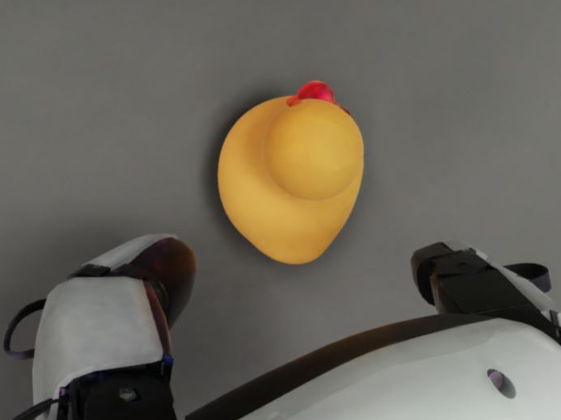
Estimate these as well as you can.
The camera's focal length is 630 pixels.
Not the pixel distance, the real one: how far is the yellow duck @ 295,195 from the surface at 245,156? (Unit: centimetres) A rough figure will do. Just the number.
Answer: 3
What's the spatial distance between the surface at 423,255 and the surface at 522,380? (Unit: centimetres) A rough figure will do. Just the number.
Answer: 10
How far is the yellow duck @ 295,195 from where the picture was taken? (Unit: centimetres) A rough figure will do. Just the number.
Answer: 24
For this image, determine the depth of the surface at 459,52. (Unit: centimetres) A rough figure will do. Just the number.
Answer: 31
